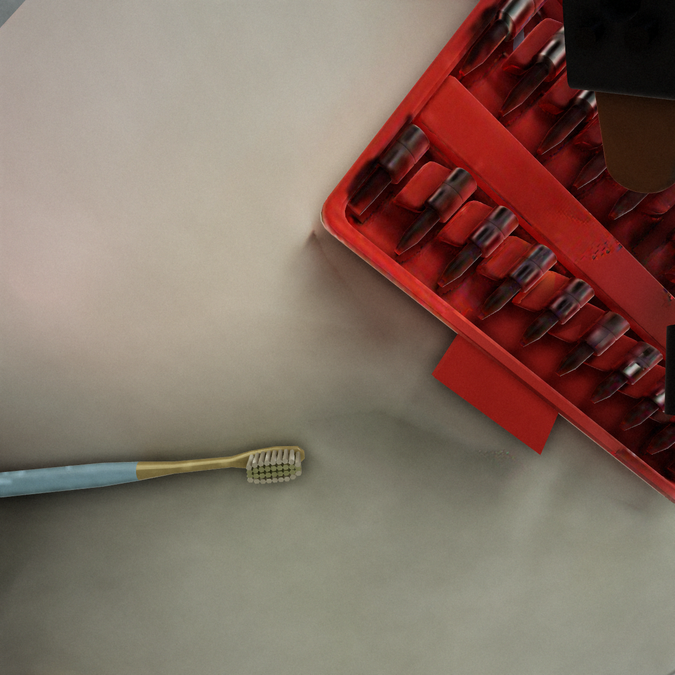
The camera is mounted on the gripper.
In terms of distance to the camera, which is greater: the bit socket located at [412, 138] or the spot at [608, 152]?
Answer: The bit socket located at [412, 138].
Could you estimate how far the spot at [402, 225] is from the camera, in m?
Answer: Roughly 0.159m.
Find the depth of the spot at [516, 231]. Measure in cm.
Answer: Roughly 16.4cm.
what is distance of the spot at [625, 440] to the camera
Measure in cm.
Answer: Roughly 19.7cm.
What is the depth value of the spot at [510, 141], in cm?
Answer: Roughly 14.7cm.
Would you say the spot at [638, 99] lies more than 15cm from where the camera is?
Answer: No.
